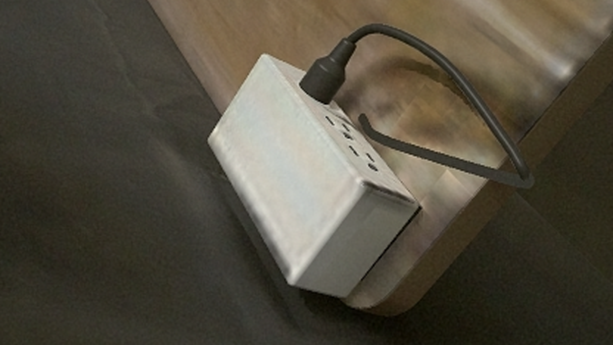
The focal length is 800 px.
1. Distance of the point at (183, 103) from the lens? In m, please.
Around 0.567 m.
2. Which is closer: the point at (576, 328), the white power outlet box seen at (348, 223)?
The white power outlet box seen at (348, 223).
3. distance from camera to the point at (596, 342)? In m, please.
Around 0.658 m.
4. In this photo, does the point at (330, 174) lie less than 0.17 m from the point the shot was taken from? True or false?
False.
